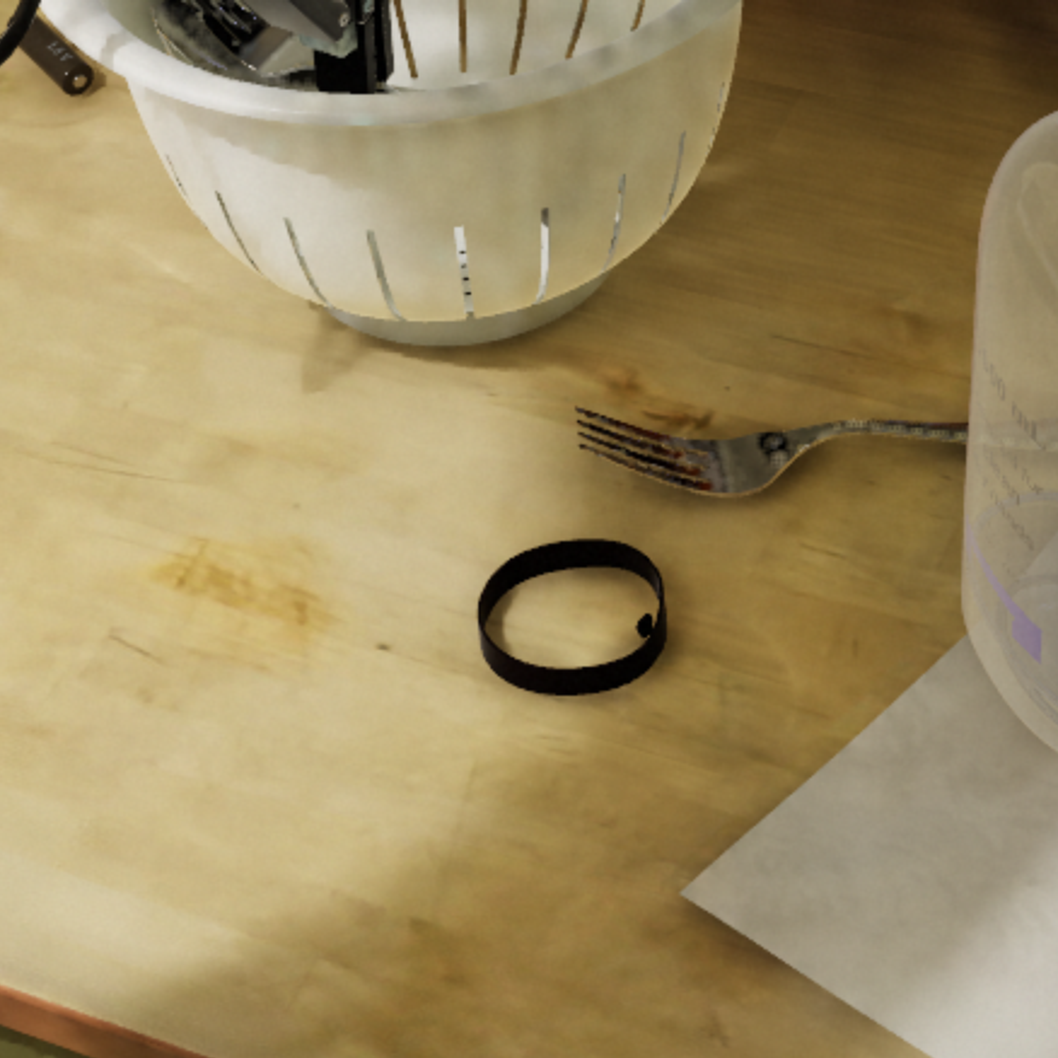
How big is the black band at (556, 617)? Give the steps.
True span ≈ 6.3 cm
Edge pixels: (478, 617), (666, 617)
Span in pixels = 666 - 478 = 188 px
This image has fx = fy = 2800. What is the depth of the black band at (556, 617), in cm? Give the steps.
Distance = focal length × true span / span in pixels = 2800 × 6.3 / 188 = 93.8 cm
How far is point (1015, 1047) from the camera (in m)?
0.793
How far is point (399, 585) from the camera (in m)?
0.930
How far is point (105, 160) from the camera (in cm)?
108.9
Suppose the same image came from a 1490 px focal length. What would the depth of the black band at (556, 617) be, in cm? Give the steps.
Distance = focal length × true span / span in pixels = 1490 × 6.3 / 188 = 49.9 cm
